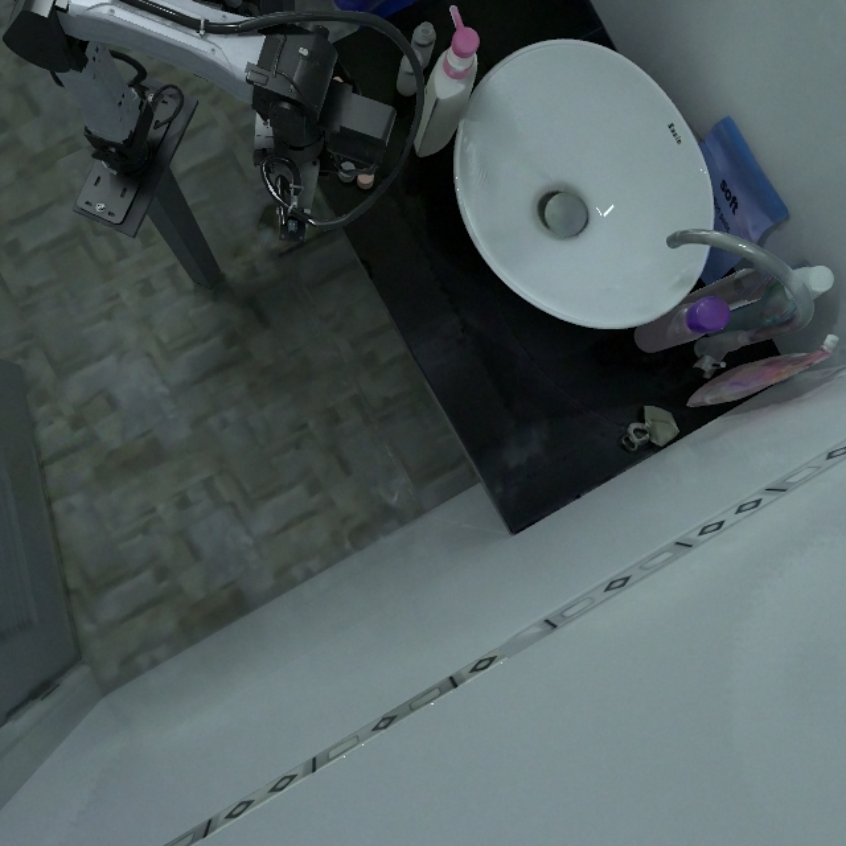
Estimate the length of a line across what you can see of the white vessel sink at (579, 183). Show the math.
Physical span ≈ 40.2 cm
Edge pixels: (499, 62), (666, 313)
Span in the image = √((666 − 499)² + (313 − 62)²) = 301 px
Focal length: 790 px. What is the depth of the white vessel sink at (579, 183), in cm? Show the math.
Depth = focal length × physical span ÷ span in the image = 790 × 40.2 ÷ 301 = 105.5 cm
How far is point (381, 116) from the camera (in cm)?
79.1
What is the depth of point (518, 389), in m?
1.18
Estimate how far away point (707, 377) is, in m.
1.15
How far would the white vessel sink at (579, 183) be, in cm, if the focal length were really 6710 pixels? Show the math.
Depth = focal length × physical span ÷ span in the image = 6710 × 40.2 ÷ 301 = 896.2 cm
